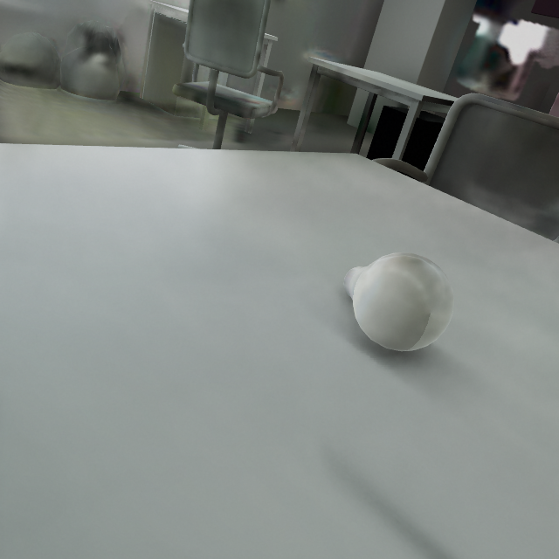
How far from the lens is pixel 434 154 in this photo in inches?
60.07

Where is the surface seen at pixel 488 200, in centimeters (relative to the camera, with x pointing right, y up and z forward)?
(58.8, 22.2, 150.0)

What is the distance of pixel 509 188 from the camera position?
1.466 metres

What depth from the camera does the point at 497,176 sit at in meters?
1.479

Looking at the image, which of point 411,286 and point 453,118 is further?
point 453,118

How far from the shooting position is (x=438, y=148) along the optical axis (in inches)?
59.75

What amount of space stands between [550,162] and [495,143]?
0.493 ft

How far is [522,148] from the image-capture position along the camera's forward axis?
4.709ft

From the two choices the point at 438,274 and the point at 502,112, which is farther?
the point at 502,112

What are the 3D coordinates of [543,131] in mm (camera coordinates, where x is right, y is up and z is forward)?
(693, 389, 1401)

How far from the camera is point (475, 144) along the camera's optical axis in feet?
4.888

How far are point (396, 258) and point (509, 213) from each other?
127.3cm

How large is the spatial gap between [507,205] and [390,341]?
128.9 centimetres

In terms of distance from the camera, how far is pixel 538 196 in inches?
56.03

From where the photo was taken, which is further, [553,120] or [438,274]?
[553,120]

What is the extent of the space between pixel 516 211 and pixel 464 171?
7.18 inches

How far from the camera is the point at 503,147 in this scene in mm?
1459
